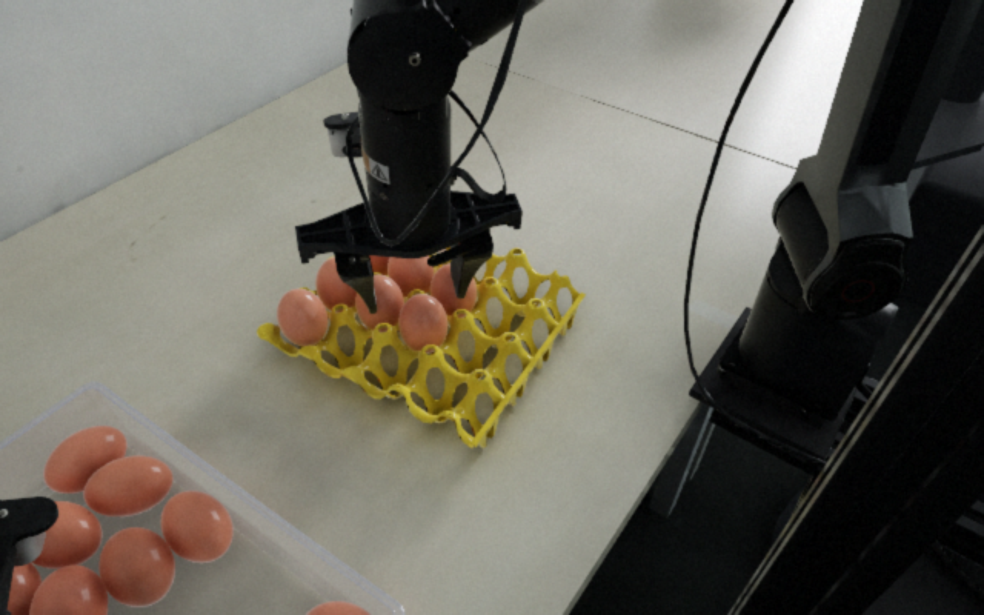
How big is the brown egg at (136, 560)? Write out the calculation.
Actual size ≈ 5.0 cm
Endpoints: (136, 527), (136, 607)
Apparent size = 607 - 527 = 80 px
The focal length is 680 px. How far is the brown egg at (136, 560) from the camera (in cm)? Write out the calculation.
Distance from the camera = focal length · actual size / apparent size = 680 · 5.0 / 80 = 42.5 cm
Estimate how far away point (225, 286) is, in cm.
68.5
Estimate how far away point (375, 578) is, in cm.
47.7
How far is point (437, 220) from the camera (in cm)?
46.7
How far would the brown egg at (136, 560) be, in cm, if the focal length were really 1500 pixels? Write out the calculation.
Distance from the camera = focal length · actual size / apparent size = 1500 · 5.0 / 80 = 93.8 cm
